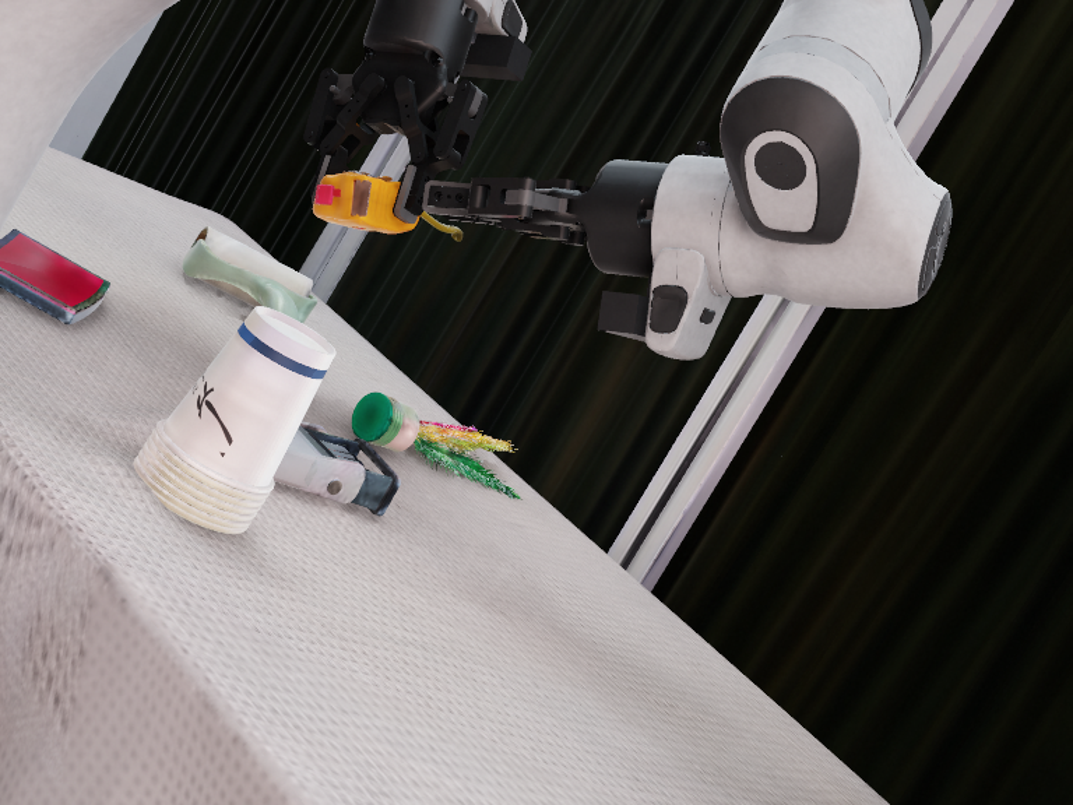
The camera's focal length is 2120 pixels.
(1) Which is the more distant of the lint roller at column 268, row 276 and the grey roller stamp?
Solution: lint roller
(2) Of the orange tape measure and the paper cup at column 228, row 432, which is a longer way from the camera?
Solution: orange tape measure
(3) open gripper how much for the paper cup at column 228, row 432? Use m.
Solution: 0.06
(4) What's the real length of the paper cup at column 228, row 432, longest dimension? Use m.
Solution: 0.11
